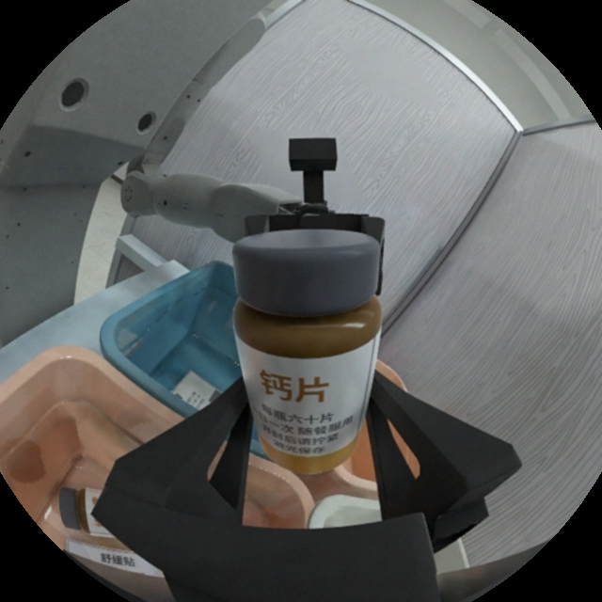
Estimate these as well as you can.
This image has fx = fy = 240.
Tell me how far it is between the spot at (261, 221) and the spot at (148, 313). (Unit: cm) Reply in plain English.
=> Straight-line distance, the spot at (261, 221) to the spot at (148, 313): 16.2 centimeters.
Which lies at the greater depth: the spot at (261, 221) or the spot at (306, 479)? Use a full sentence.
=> Of the spot at (261, 221) and the spot at (306, 479), the camera is farther from the spot at (306, 479).
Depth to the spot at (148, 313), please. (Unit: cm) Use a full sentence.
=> Measured from the camera, the spot at (148, 313) is 22.3 centimeters away.
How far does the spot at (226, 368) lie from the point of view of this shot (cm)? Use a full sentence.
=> The camera is separated from the spot at (226, 368) by 43.9 centimeters.
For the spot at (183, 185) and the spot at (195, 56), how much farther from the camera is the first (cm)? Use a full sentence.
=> Behind the spot at (195, 56), at a greater camera distance, sits the spot at (183, 185), by 18.3 centimeters.
